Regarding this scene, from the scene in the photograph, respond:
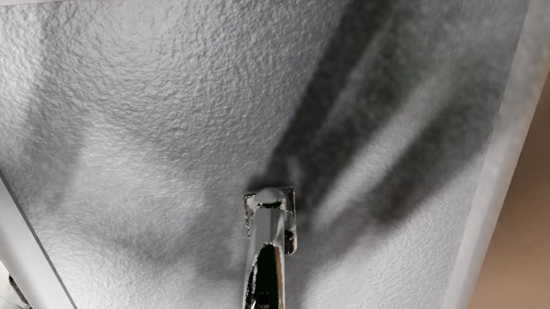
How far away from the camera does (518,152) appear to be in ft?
0.440

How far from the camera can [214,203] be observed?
5.15 inches

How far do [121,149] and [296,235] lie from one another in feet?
0.159

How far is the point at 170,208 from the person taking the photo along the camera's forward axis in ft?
0.427

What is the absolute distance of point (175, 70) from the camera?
0.105 meters

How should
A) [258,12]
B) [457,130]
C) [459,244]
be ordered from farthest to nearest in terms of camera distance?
1. [459,244]
2. [457,130]
3. [258,12]

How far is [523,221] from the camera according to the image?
34.1 cm

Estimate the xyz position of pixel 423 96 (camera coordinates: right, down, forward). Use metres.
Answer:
(0.037, -0.014, 0.117)

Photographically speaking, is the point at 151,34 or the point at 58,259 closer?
the point at 151,34

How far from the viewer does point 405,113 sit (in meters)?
0.120

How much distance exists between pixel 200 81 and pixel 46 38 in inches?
1.20

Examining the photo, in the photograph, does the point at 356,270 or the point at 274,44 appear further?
the point at 356,270

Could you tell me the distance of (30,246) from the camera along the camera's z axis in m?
0.131

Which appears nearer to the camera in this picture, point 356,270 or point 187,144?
point 187,144

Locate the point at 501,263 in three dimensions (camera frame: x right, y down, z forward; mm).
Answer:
(180, 87, 374)

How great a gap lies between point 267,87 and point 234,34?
15mm

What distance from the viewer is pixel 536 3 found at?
103 mm

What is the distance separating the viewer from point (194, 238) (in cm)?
13.9

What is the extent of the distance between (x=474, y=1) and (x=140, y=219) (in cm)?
9.8

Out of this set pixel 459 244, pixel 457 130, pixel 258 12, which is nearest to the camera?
pixel 258 12

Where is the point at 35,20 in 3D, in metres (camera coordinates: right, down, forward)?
(-0.045, -0.026, 0.095)

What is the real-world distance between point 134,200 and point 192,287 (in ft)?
0.133

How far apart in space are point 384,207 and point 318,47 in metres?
0.057
